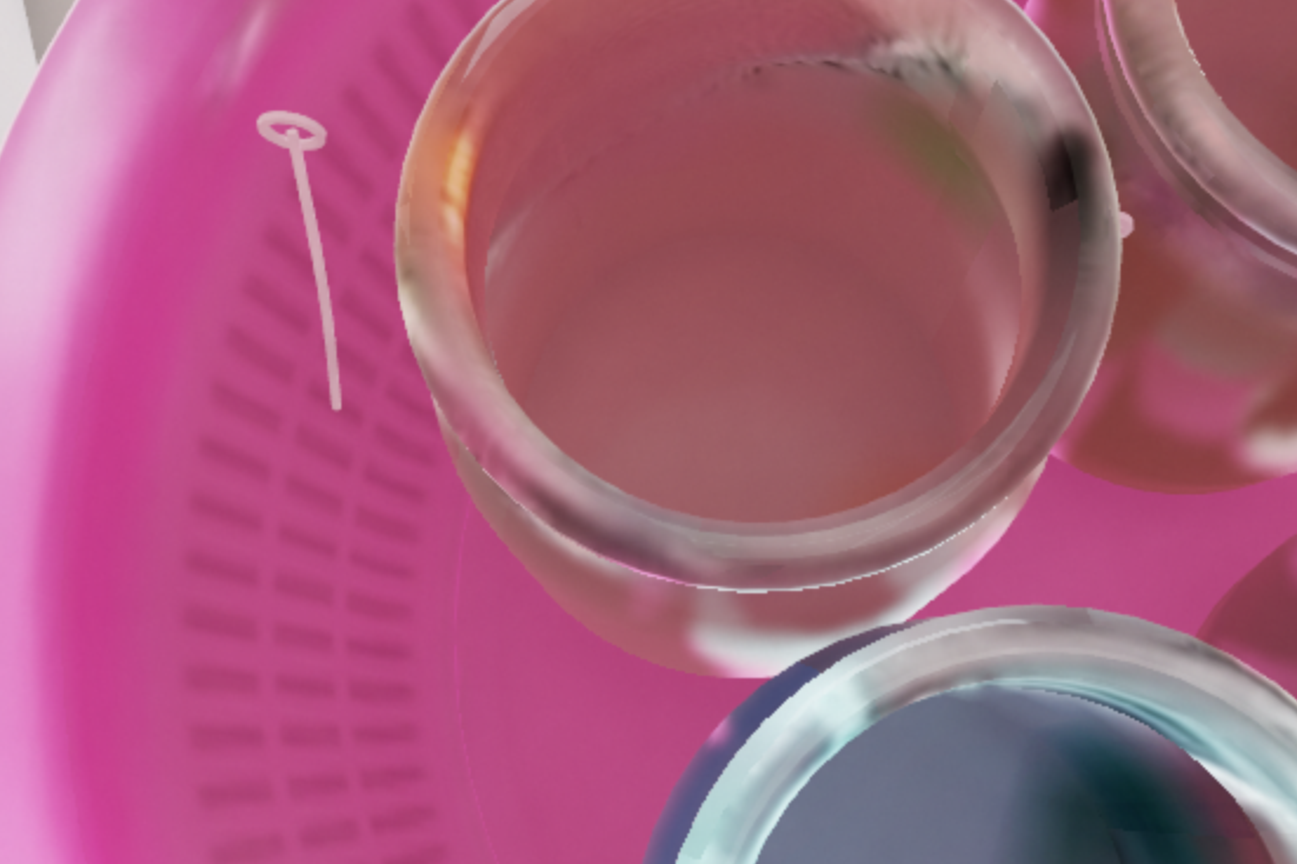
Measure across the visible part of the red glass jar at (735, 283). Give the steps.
Real span ≈ 7.6 cm
Opposite edges: (435, 409), (1099, 131)
Span in the image = √((1099 − 435)² + (409 − 131)²) = 720 px
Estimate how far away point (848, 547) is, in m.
0.127
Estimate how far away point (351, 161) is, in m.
0.180
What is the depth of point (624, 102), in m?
0.174
